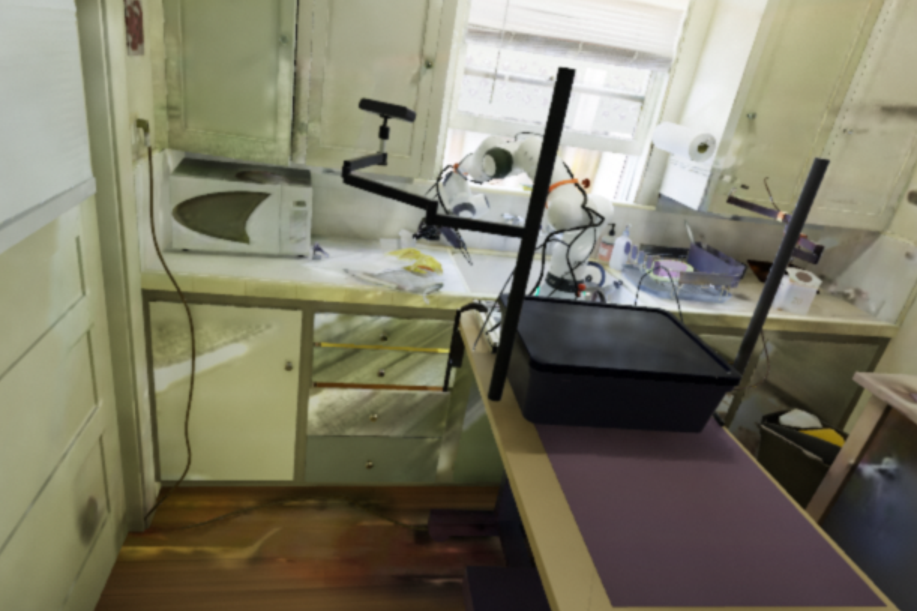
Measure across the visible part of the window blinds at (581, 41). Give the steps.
Actual size ~ 84.9 cm
Opposite edges: (470, 18), (672, 61)
Size in pixels = sqrt((672 - 470)**2 + (61 - 18)**2) = 207 px
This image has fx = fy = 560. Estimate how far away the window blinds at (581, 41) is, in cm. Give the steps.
Depth = focal length * actual size / size in pixels = 560 * 84.9 / 207 = 229.7 cm
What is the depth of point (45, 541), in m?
1.37
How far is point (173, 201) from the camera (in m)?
1.86
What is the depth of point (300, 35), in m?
1.75
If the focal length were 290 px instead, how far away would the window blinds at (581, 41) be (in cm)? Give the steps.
Depth = focal length * actual size / size in pixels = 290 * 84.9 / 207 = 118.9 cm
